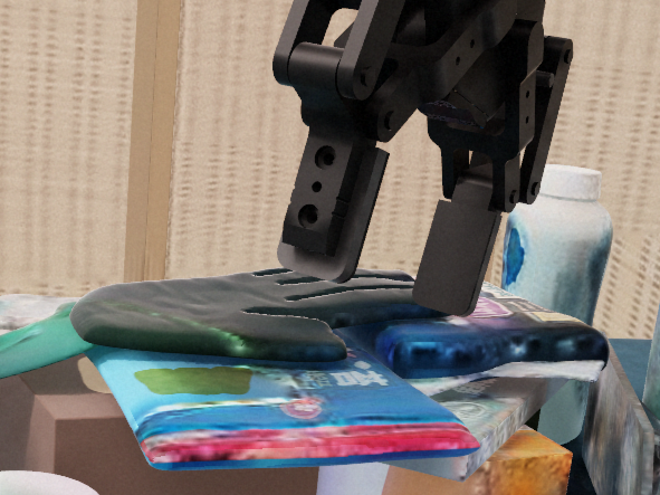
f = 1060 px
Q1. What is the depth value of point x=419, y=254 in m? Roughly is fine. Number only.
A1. 1.60

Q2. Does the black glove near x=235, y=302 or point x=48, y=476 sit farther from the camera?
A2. black glove near x=235, y=302

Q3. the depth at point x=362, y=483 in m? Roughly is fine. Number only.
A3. 0.49

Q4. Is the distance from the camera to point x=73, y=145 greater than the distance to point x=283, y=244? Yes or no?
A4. yes

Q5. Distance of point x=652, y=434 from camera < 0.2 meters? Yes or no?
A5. no

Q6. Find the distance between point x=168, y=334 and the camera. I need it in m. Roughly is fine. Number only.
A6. 0.46

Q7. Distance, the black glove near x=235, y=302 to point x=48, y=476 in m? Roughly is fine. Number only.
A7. 0.13

